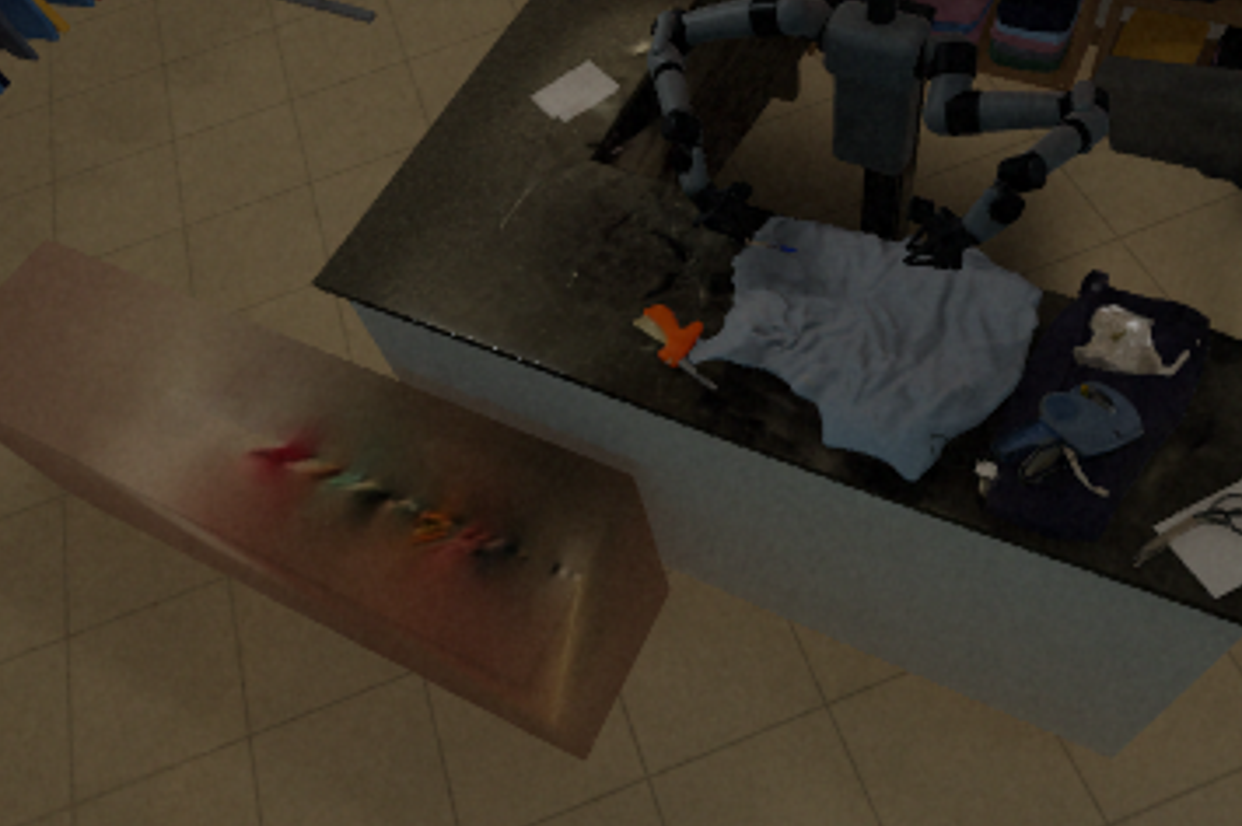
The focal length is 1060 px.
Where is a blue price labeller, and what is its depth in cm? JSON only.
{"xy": [1093, 418], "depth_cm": 180.6}
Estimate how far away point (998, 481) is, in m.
1.817
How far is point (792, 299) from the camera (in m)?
2.093
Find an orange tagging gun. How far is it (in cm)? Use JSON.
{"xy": [683, 341], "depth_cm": 207.3}
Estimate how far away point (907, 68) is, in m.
2.084
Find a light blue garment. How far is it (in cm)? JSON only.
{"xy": [834, 348], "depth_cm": 200.0}
